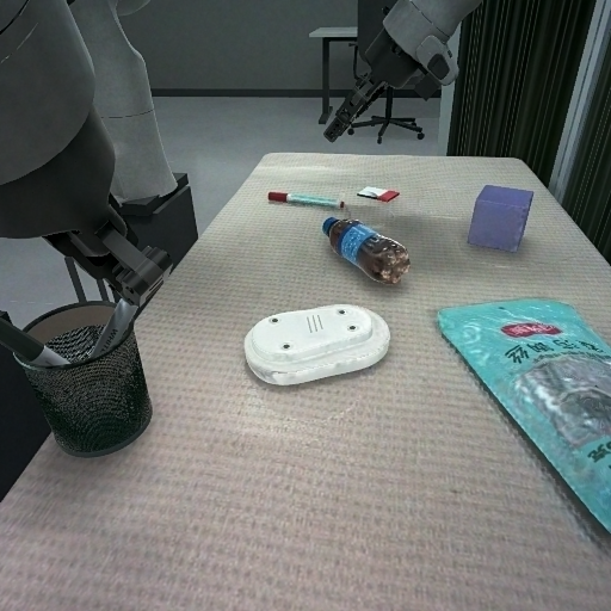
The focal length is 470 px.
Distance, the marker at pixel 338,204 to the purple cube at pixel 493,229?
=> My estimate is 263 millimetres.
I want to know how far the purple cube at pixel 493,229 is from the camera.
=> Roughly 673 millimetres from the viewpoint.
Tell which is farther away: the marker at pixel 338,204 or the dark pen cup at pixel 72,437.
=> The marker is further.
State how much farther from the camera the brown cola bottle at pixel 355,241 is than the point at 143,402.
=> Just about 208 millimetres.
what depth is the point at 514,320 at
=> That's 519 millimetres.
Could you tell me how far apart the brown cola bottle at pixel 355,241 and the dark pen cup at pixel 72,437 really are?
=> Roughly 395 millimetres in a straight line.
